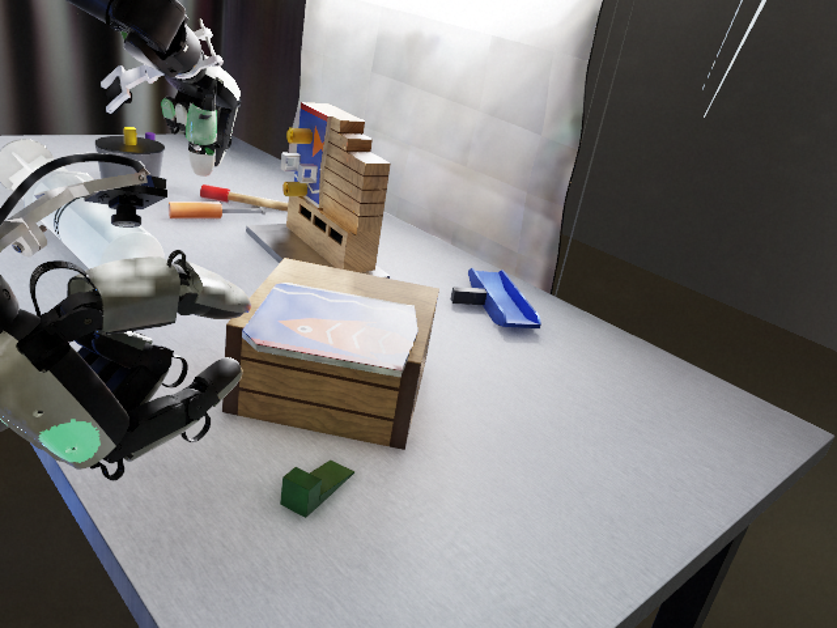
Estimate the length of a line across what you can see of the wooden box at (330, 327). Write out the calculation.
Real size ≈ 12.4 cm
Opposite edges: (255, 314), (414, 342)
Size in the image = √((414 - 255)² + (342 - 314)²) = 161 px
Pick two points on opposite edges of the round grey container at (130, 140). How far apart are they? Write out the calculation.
Real size ≈ 8.4 cm
Opposite edges: (95, 140), (155, 140)
Size in the image = 155 - 95 = 60 px
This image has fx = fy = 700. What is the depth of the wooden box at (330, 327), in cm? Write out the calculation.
Depth = focal length × real size / size in the image = 700 × 12.4 / 161 = 53.9 cm
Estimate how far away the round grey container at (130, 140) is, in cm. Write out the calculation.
Depth = focal length × real size / size in the image = 700 × 8.4 / 60 = 98.0 cm
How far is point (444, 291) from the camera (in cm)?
85.9
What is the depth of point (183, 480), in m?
0.480
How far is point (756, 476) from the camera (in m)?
0.598
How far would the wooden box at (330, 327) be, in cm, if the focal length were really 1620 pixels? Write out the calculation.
Depth = focal length × real size / size in the image = 1620 × 12.4 / 161 = 124.8 cm
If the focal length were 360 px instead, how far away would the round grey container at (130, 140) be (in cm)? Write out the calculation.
Depth = focal length × real size / size in the image = 360 × 8.4 / 60 = 50.4 cm
